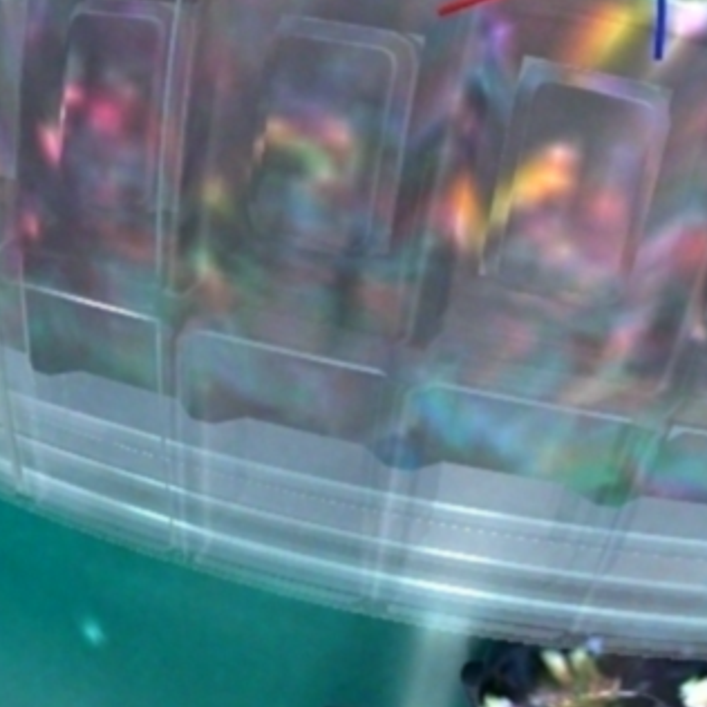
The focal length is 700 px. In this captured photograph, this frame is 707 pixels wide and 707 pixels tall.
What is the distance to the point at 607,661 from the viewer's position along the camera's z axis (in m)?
0.095

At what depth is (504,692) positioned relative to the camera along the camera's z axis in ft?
0.339

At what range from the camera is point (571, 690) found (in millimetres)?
98

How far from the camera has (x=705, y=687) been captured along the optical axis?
0.308ft

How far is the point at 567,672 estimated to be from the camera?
9.7cm

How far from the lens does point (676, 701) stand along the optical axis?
96 millimetres

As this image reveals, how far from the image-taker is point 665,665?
0.305ft

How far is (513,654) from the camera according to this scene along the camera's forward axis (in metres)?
0.102
